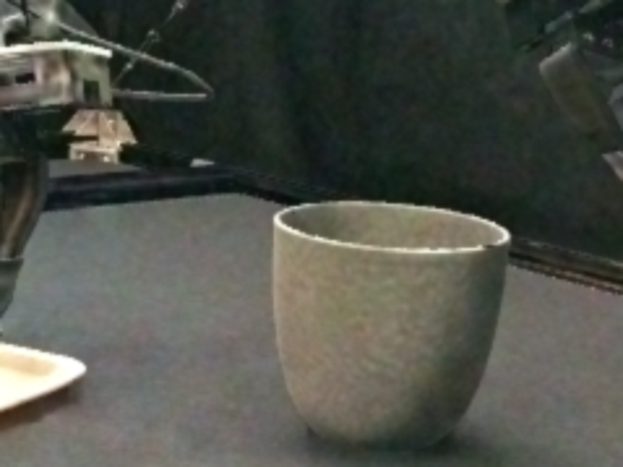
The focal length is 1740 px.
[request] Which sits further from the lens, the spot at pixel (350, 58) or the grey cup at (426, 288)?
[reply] The spot at pixel (350, 58)
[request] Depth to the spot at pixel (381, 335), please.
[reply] 73.8 cm
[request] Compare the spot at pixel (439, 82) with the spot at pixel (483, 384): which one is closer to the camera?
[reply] The spot at pixel (483, 384)
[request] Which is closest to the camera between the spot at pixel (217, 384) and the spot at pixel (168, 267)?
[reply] The spot at pixel (217, 384)
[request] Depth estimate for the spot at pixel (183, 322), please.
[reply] 97.6 cm
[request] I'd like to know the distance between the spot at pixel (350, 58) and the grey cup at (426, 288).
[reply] 58.7 cm
